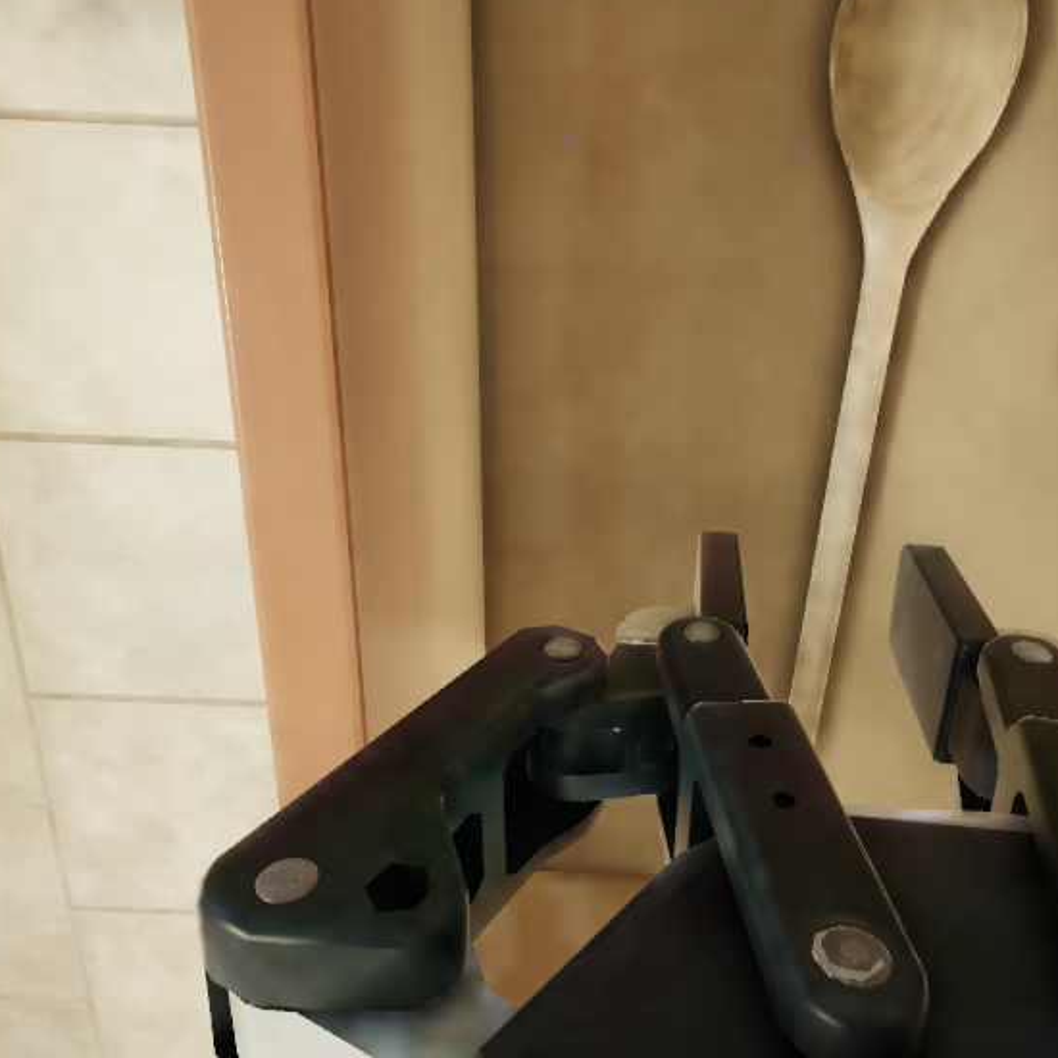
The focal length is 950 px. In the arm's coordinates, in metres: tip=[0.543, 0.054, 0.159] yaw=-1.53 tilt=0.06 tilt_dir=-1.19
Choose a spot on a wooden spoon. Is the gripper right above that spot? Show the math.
Wooden spoon: at (926, 114)
Where the gripper would land: (727, 388)
Gap right in the image ≈ 0.050 m
Gap up in the image ≈ 0.085 m
Image right, in the arm's axes = (cos(yaw), sin(yaw)) = (cos(-1.53), sin(-1.53)) = (0.041, -0.999)
Image up, in the arm's axes = (-sin(yaw), cos(yaw)) = (0.999, 0.041)
Move = gap right × image right + gap up × image up = 0.050 × (0.041, -0.999) + 0.085 × (0.999, 0.041) = (0.087, -0.046) m
New position = tip + move = (0.543, 0.054) + (0.087, -0.046) = (0.630, 0.008) m
Length of the move = √(0.087² + (-0.046)²) = 0.098 m
Lined up (within 0.02 m)? 0.098 ≥ 0.02, so no
